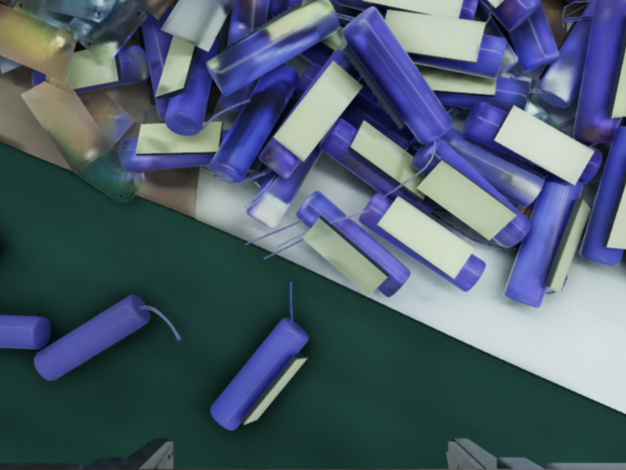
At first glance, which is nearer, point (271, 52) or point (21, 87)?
point (271, 52)

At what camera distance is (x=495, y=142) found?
262 millimetres

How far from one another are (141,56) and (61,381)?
0.193m

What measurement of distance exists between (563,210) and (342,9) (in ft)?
0.490

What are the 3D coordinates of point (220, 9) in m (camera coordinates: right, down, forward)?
(-0.044, -0.108, 0.257)

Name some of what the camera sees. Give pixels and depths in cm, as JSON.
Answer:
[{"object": "labelled purple-blue cylinder", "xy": [460, 194], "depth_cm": 25.6}]

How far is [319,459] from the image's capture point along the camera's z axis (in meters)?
0.303

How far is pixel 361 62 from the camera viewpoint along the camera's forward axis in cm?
24.4

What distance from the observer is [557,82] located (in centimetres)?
26.5

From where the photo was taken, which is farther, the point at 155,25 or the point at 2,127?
the point at 2,127

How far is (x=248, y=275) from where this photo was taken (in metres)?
0.308

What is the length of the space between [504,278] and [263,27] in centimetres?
17.9

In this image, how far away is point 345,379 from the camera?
0.302m

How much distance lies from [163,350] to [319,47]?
0.623 feet

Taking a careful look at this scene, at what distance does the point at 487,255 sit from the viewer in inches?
11.35

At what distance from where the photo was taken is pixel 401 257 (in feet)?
0.960

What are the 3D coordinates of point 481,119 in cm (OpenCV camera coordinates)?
(8.0, -5.5, 25.7)

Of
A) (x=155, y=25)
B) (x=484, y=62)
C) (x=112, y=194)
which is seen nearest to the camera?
(x=484, y=62)
